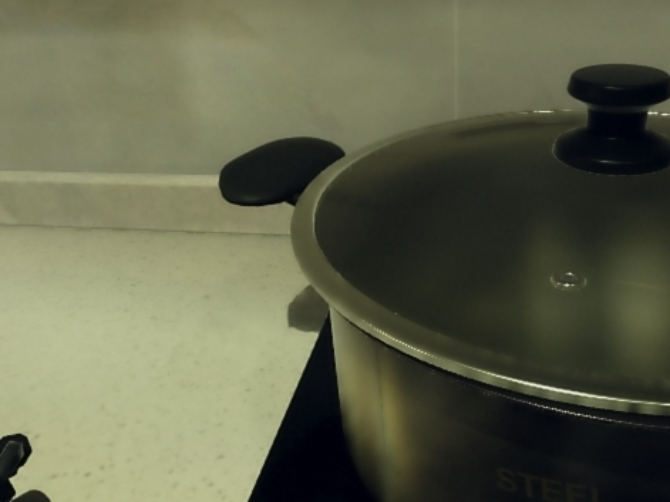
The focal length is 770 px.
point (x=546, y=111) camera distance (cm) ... 44.2
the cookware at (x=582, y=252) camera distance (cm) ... 25.9
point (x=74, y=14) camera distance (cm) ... 57.2
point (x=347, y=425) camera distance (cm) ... 33.9
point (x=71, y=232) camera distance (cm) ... 63.4
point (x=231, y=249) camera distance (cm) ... 58.7
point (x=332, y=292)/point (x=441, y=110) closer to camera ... point (x=332, y=292)
